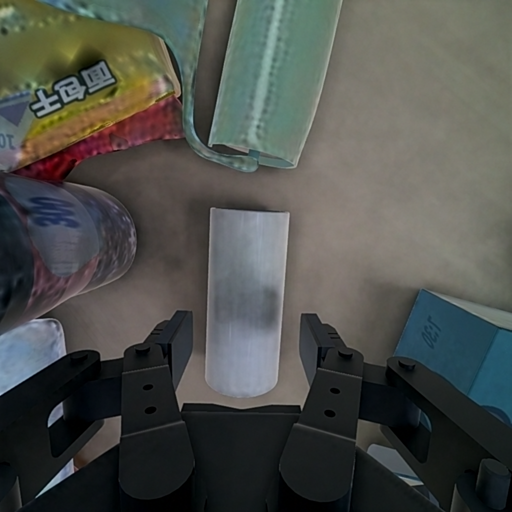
To center the white paper roll at (x=238, y=256) on the tool axis, the gripper moves 0.4 cm to the left and 3.5 cm up.
To line the gripper up with the green lint roller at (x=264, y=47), it needs to move 0.8 cm to the right.
Aligning the claw with point (x=457, y=37) in the end effector's frame takes 12.2 cm to the right and 15.4 cm up.
Relative to the jaws, the side-to-side position of point (x=164, y=81) is 3.9 cm to the left.
Pointing the fingers straight at point (x=480, y=161) calls for a shift of 14.3 cm to the right and 8.5 cm up.
